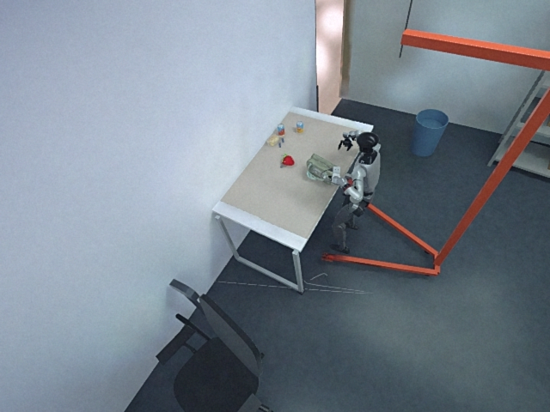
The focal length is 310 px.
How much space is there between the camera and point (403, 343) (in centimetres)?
237.1

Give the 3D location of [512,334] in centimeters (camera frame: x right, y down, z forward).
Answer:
(178.2, 96.4, 231.8)

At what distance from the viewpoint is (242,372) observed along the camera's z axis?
1.96m

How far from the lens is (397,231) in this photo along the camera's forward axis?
293.6 centimetres

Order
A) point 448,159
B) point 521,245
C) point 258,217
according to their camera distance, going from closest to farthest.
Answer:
point 258,217 → point 521,245 → point 448,159

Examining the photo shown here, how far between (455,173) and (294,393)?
2.64 metres

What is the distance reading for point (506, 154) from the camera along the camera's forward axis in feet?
5.14

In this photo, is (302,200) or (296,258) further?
(302,200)

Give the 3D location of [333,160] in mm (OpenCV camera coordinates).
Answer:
(481, -368, 2523)

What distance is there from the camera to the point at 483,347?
7.521 feet

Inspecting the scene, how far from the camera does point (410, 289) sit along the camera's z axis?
2.60m

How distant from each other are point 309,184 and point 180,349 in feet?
5.64

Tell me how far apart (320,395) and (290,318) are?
1.948 ft

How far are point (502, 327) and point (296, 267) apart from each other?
1.65m

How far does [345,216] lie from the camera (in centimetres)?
246.4

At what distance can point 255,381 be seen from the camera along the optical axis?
6.292 ft

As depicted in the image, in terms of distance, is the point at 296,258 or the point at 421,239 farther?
the point at 421,239
